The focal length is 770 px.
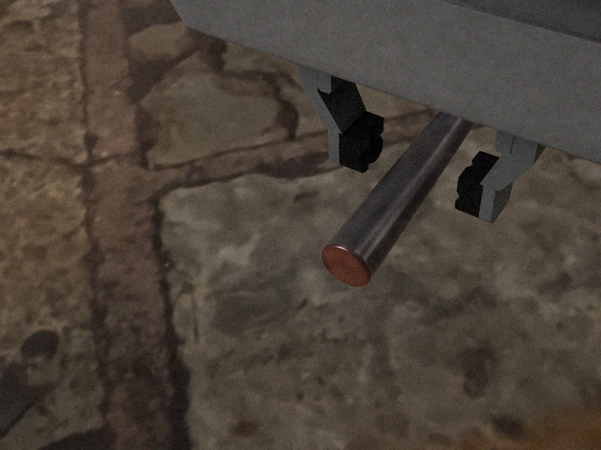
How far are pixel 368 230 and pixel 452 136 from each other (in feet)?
0.197

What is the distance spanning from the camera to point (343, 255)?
0.253 m

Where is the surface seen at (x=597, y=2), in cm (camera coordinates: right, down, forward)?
(7.6, -5.7, 19.6)

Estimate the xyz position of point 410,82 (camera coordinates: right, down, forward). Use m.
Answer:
(0.035, -0.045, 0.242)

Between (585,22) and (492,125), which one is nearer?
(585,22)

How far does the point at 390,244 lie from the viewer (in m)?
0.261

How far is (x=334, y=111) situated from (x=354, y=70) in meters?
0.034

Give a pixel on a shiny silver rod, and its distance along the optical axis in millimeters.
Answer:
[412, 178], 273 millimeters

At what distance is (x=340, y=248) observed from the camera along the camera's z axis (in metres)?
0.252

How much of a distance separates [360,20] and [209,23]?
0.217 ft

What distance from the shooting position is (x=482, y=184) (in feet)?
0.863

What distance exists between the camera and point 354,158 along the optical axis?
11.51 inches

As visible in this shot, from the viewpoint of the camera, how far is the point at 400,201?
26.7 centimetres

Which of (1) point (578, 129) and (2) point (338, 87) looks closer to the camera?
(1) point (578, 129)

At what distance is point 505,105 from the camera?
22.7cm

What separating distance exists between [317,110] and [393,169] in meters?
0.037

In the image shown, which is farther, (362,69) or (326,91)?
(326,91)

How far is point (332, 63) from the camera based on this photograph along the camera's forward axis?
257 mm
